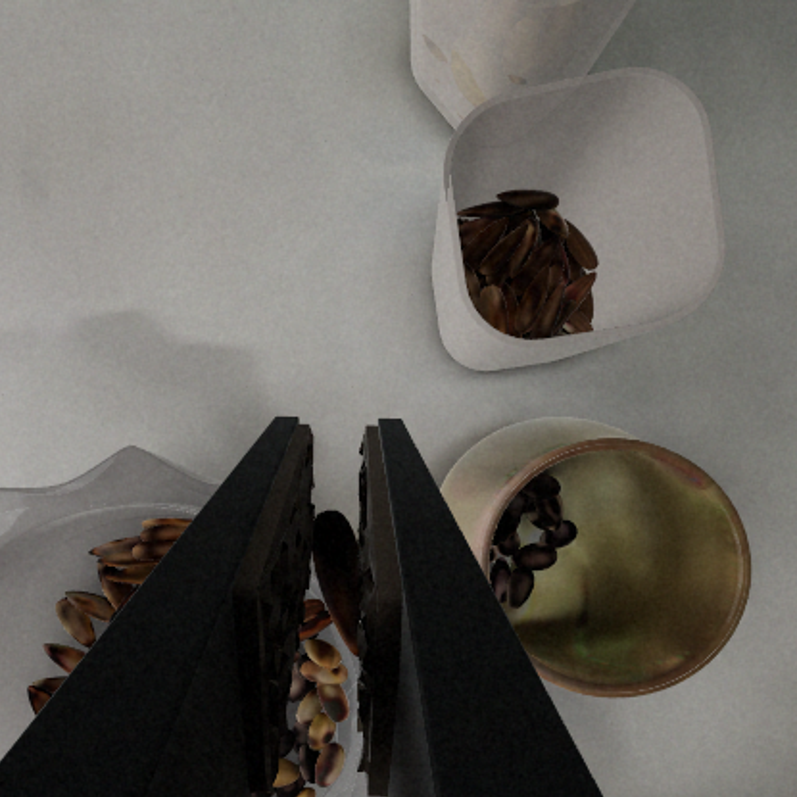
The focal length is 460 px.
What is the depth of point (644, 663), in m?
0.12
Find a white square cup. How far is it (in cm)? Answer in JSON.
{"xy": [655, 231], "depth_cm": 12.9}
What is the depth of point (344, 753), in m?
0.16
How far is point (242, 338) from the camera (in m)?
0.18
